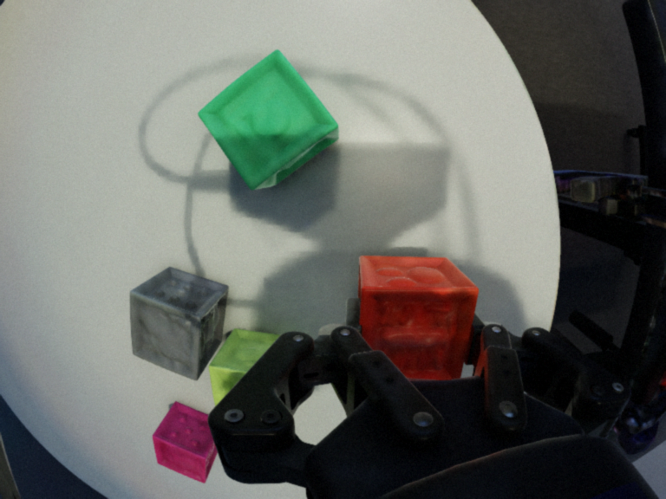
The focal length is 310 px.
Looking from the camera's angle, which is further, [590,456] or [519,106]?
[519,106]

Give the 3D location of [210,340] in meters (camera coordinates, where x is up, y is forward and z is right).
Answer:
(-0.067, 0.208, -0.091)

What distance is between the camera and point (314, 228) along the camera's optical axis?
20.7 centimetres

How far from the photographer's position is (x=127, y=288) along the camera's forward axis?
0.747 feet

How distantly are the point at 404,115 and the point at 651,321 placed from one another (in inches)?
11.61

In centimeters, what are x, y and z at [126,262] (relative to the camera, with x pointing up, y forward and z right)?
(-1.2, 22.1, -17.7)

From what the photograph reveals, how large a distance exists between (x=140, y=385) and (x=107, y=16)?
0.365 meters

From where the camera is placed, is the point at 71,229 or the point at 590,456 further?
the point at 71,229

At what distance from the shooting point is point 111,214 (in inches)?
8.31

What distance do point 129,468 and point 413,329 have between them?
1.634ft

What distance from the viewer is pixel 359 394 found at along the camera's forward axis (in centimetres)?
9.6

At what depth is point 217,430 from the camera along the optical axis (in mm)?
66

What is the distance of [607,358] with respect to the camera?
0.792 feet

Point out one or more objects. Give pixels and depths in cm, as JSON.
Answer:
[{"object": "pink building block", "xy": [173, 444], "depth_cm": 20.8}, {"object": "grey building block", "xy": [159, 313], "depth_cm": 17.3}, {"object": "green building block", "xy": [259, 146], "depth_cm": 14.7}]

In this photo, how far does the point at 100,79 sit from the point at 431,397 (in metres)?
0.316

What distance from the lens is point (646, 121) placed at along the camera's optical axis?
151 millimetres

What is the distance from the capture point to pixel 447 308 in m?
0.129

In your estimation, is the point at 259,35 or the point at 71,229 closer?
the point at 259,35
